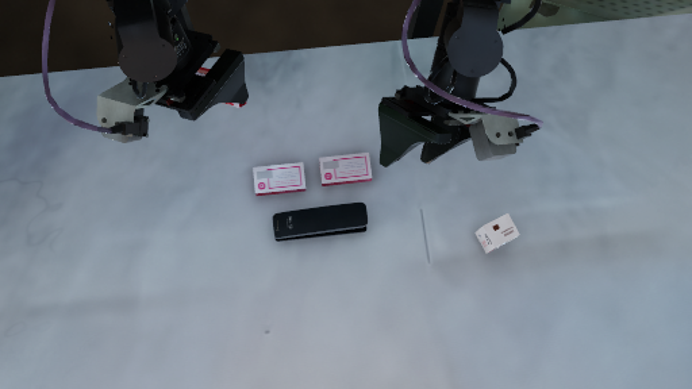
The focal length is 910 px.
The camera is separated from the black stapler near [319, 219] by 1.15 m.
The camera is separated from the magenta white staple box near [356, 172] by 1.19 m.
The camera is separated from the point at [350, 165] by 1.19 m.
